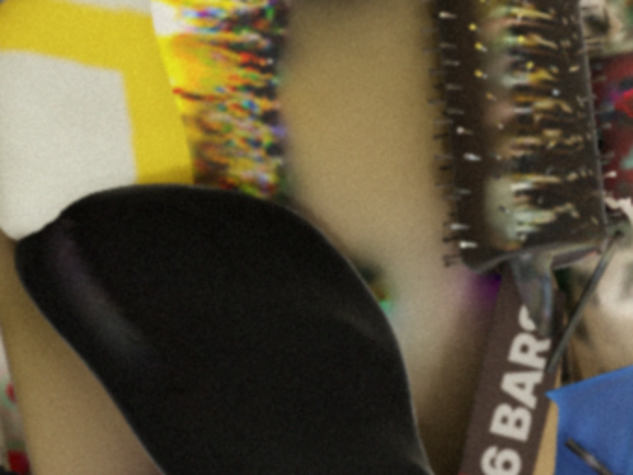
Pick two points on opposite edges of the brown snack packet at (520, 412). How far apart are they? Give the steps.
Actual size ≈ 2.9 cm
Edge pixels: (471, 410), (558, 415)
Size in pixels = √((558 − 471)² + (415 − 410)²) = 87 px
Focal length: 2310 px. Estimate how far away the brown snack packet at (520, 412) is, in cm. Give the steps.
Distance = focal length × actual size ÷ size in pixels = 2310 × 2.9 ÷ 87 = 77.0 cm
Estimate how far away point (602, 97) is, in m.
0.760
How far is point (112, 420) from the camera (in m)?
0.735
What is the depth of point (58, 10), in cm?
74.8
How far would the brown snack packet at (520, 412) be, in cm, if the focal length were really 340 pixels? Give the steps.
Distance = focal length × actual size ÷ size in pixels = 340 × 2.9 ÷ 87 = 11.3 cm
